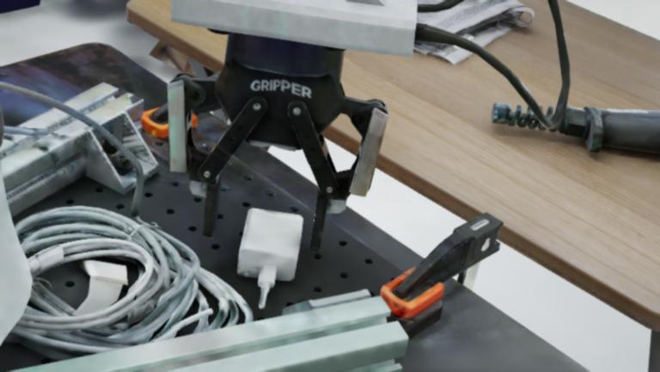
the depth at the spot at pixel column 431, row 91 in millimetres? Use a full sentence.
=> The spot at pixel column 431, row 91 is at a depth of 991 mm.
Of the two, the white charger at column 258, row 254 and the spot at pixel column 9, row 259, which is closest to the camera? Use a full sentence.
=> Of the spot at pixel column 9, row 259 and the white charger at column 258, row 254, the one nearer the lens is the spot at pixel column 9, row 259.
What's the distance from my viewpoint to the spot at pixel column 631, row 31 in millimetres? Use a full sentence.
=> The depth of the spot at pixel column 631, row 31 is 1175 mm.
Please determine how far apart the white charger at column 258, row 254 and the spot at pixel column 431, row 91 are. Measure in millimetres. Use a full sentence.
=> As the crow flies, the white charger at column 258, row 254 to the spot at pixel column 431, row 91 is 362 mm.
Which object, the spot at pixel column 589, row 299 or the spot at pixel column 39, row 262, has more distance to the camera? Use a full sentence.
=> Of the spot at pixel column 589, row 299 and the spot at pixel column 39, row 262, the one with the larger depth is the spot at pixel column 589, row 299.
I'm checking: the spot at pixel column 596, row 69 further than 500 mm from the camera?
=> yes
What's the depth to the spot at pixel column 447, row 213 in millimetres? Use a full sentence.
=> In this image, the depth of the spot at pixel column 447, row 213 is roughly 2095 mm.
